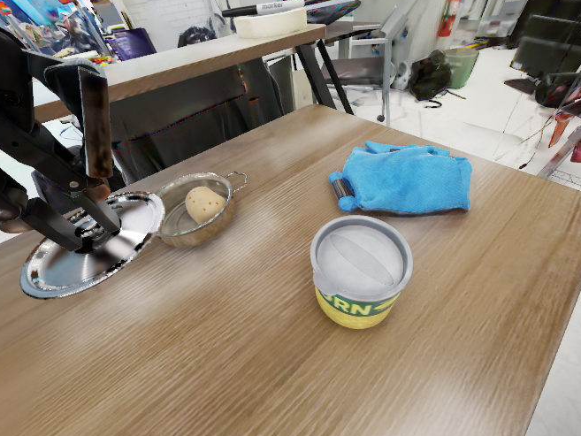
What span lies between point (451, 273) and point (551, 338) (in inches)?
2.60

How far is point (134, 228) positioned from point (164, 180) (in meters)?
0.184

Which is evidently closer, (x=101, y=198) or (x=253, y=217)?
(x=101, y=198)

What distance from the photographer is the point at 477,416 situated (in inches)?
4.89

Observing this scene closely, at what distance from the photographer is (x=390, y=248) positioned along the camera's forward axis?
0.149 m

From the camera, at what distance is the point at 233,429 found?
0.454ft

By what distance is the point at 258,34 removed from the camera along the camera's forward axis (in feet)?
1.060

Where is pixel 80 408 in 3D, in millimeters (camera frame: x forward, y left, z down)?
(158, 142, 129)

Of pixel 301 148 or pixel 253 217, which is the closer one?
pixel 253 217

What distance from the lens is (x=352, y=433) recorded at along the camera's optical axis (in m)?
0.129

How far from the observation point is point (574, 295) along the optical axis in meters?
0.156

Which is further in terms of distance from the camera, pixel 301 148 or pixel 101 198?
pixel 301 148

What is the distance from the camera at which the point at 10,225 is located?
5.38 inches

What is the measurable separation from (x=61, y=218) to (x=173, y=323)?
0.365 feet

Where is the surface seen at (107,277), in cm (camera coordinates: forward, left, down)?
(14.4, 11.5, 3.7)

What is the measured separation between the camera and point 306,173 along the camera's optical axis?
299mm

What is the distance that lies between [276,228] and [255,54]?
0.242m
